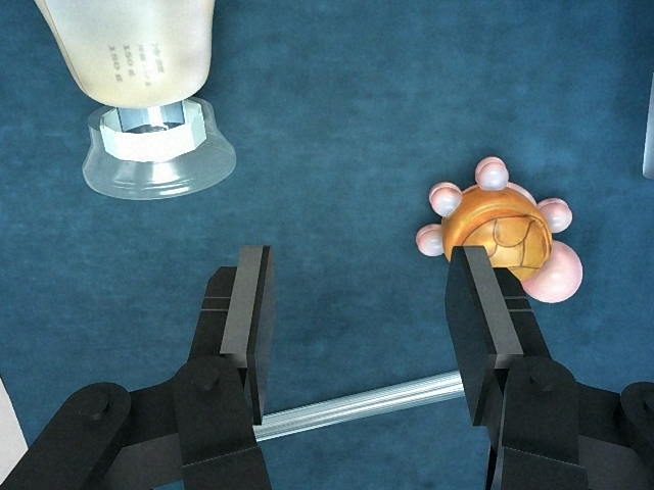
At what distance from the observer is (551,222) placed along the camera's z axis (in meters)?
0.284

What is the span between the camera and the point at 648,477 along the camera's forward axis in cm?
10.9

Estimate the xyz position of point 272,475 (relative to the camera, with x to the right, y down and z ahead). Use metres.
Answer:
(-0.036, 0.151, 0.405)

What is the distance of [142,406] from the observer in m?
0.113

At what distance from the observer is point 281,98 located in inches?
10.27

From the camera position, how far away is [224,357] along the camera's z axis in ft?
0.389

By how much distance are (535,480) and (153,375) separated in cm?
29.1

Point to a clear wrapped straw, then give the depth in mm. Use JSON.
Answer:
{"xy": [439, 386], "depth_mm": 350}

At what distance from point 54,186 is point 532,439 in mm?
244

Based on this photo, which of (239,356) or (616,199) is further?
(616,199)

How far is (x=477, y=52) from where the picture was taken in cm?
25.4

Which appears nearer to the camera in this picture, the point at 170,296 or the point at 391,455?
the point at 170,296

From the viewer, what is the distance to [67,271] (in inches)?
12.03

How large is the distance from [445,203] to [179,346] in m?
0.164

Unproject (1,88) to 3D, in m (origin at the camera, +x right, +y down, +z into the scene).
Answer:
(-0.133, -0.064, 0.253)

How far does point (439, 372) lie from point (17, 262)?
23.3 cm

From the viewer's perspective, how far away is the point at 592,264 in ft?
1.047
